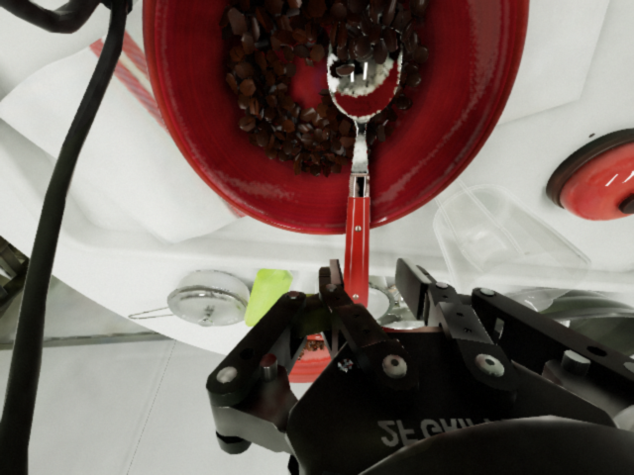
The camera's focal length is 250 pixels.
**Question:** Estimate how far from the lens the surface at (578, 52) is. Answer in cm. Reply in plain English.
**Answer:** Looks like 14.9cm.

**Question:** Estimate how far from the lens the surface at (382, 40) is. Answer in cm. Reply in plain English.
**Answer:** Looks like 12.5cm.

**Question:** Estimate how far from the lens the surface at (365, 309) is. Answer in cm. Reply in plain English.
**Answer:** Looks like 9.8cm.

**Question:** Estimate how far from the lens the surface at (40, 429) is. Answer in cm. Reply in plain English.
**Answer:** Looks like 67.9cm.

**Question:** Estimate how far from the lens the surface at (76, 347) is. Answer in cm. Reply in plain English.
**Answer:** Looks like 83.3cm.

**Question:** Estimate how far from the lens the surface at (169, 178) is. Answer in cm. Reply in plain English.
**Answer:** Looks like 19.5cm.

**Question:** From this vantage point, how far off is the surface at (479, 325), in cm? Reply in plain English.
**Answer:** 8.9cm.

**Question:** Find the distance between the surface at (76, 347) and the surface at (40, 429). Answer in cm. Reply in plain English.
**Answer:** 22.3cm

